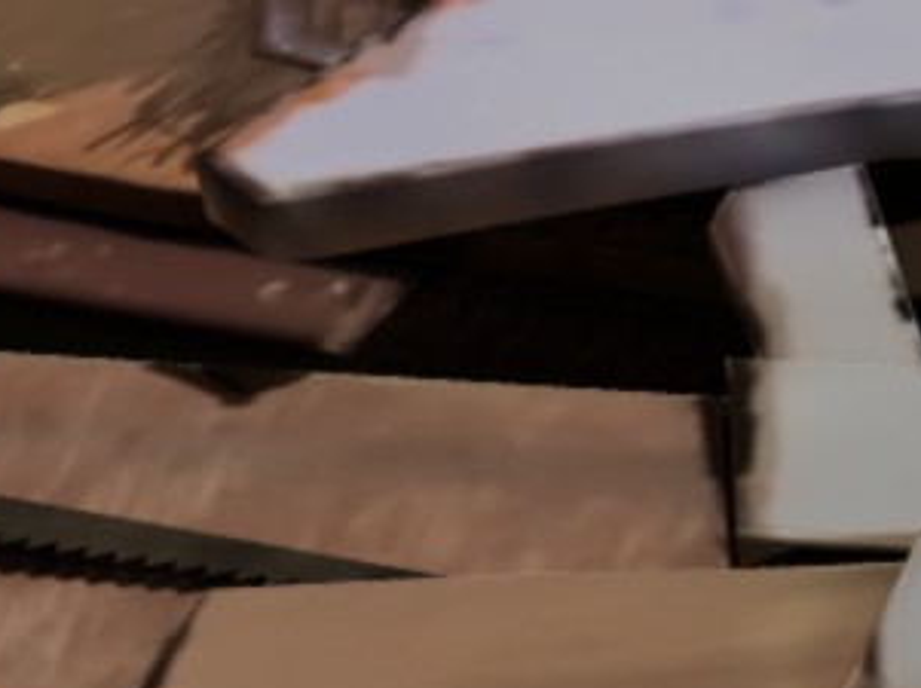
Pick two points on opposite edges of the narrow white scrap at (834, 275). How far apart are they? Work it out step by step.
True size: about 2.1 cm
Edges: (734, 308), (893, 256)
Apparent size = sqrt((893 - 734)^2 + (308 - 256)^2) = 167 px
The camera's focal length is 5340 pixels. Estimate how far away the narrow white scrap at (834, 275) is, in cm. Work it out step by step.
Depth = focal length * true size / apparent size = 5340 * 2.1 / 167 = 67.1 cm
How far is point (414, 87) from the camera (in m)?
0.669
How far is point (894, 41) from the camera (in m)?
0.673
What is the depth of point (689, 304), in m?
0.699
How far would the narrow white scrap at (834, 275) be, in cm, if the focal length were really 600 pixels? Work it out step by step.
Depth = focal length * true size / apparent size = 600 * 2.1 / 167 = 7.5 cm
